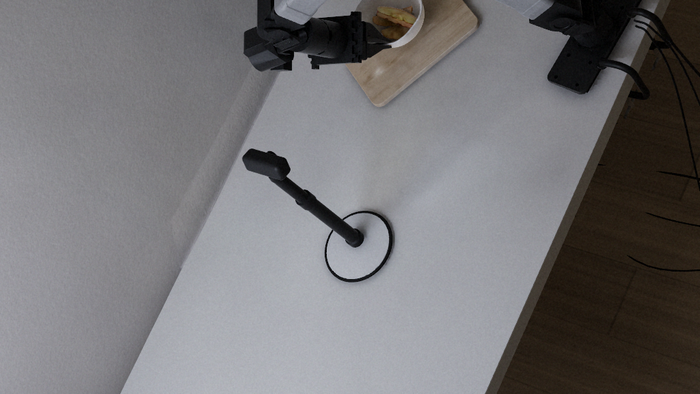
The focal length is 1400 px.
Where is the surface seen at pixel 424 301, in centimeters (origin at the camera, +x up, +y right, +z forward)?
(-16.0, 11.3, 212.5)

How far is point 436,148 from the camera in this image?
2.23m

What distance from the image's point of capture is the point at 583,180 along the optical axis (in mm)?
2090

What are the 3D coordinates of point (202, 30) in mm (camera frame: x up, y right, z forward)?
(272, -240, 2278)

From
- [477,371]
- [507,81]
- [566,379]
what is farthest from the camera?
[566,379]

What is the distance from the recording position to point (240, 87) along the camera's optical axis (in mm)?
2386

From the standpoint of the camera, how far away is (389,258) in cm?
218.6

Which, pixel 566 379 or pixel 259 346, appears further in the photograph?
pixel 566 379

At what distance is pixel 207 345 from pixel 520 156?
1.967 feet

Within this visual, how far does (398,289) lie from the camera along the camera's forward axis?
84.88 inches

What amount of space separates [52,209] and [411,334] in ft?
1.89

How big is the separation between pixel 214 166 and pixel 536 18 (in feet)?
2.10

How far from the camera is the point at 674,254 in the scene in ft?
9.06

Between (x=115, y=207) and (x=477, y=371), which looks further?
(x=115, y=207)

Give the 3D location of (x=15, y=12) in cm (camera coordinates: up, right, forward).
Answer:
(26.0, -47.3, 197.2)

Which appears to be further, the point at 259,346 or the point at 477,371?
the point at 259,346

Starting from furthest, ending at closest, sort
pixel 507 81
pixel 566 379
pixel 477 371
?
1. pixel 566 379
2. pixel 507 81
3. pixel 477 371

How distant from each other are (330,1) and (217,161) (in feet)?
1.15

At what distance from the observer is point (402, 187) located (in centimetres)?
222.8

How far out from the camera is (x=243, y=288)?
2299 millimetres

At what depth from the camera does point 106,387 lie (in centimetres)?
231.3

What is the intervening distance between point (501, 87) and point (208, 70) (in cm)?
48.6

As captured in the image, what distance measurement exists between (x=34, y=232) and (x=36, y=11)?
336 millimetres
